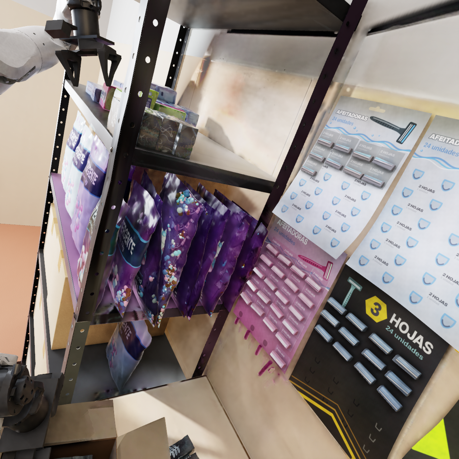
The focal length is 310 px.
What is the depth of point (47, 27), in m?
0.642
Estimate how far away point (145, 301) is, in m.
0.697
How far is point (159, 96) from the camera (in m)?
1.022
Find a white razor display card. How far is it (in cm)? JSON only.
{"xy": [369, 132], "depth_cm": 60.4}
